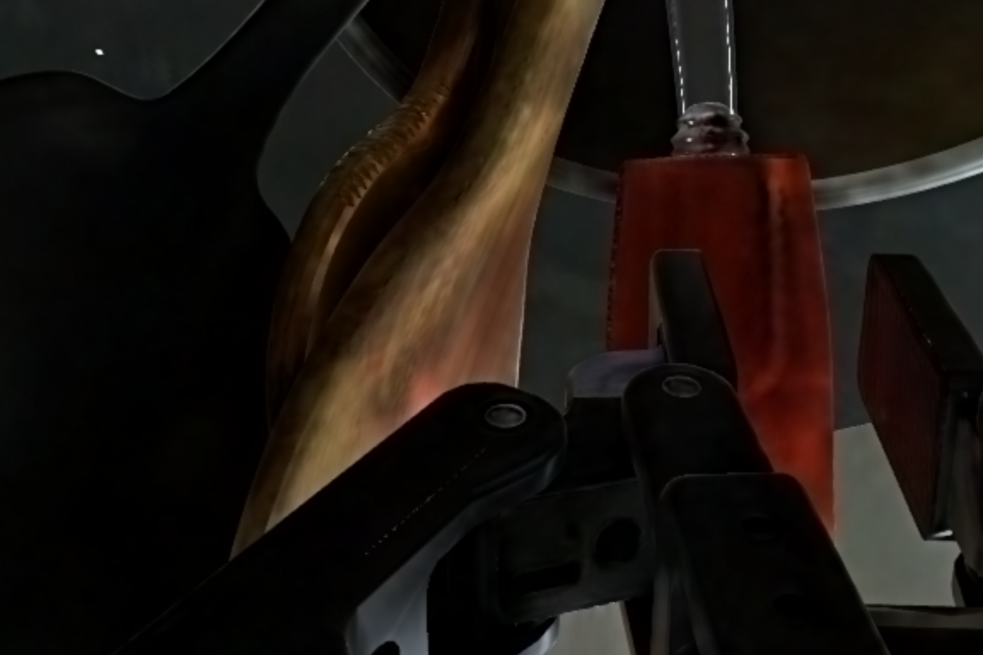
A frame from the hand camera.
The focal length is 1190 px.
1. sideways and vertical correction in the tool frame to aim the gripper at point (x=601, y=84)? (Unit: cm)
2.4 cm left, 1.6 cm up
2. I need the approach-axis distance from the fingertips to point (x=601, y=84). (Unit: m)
around 0.066 m
